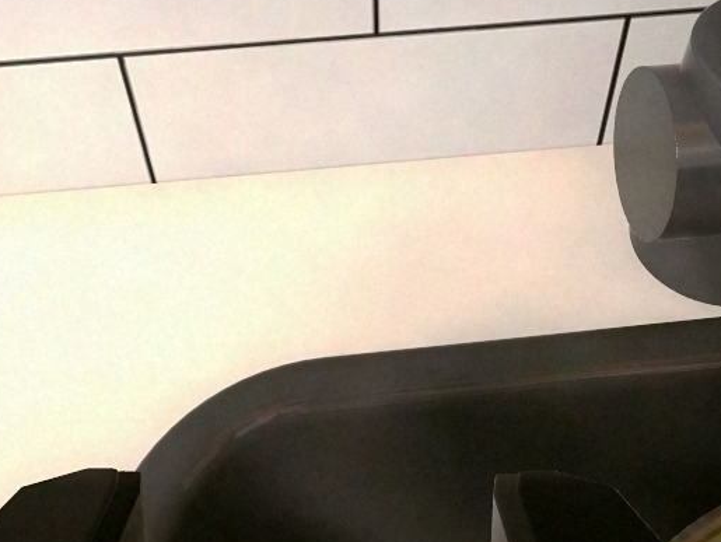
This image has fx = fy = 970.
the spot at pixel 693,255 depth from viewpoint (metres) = 0.18
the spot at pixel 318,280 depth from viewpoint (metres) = 0.19
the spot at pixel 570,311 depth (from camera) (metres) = 0.19
